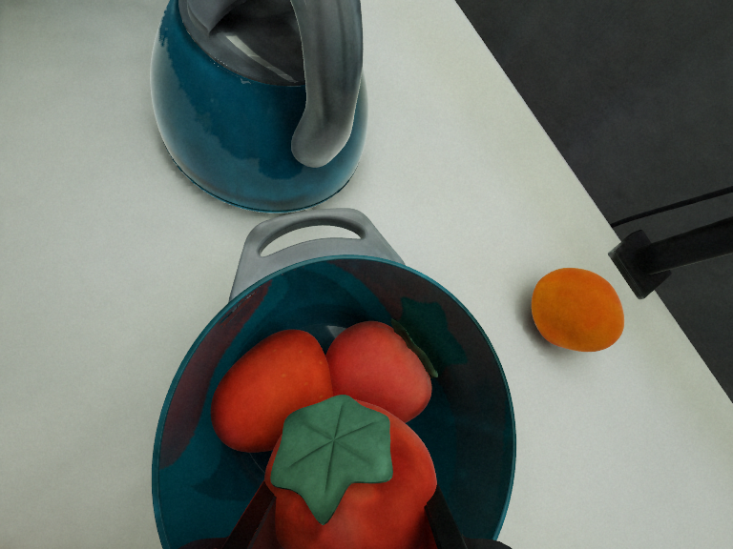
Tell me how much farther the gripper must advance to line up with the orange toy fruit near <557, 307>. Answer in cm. 8.4 centimetres
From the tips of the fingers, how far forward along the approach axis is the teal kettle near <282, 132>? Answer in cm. 2.2 centimetres
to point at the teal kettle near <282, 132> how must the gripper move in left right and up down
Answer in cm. 3.4 centimetres to the left, 14.8 centimetres up
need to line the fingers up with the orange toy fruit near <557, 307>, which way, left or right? right
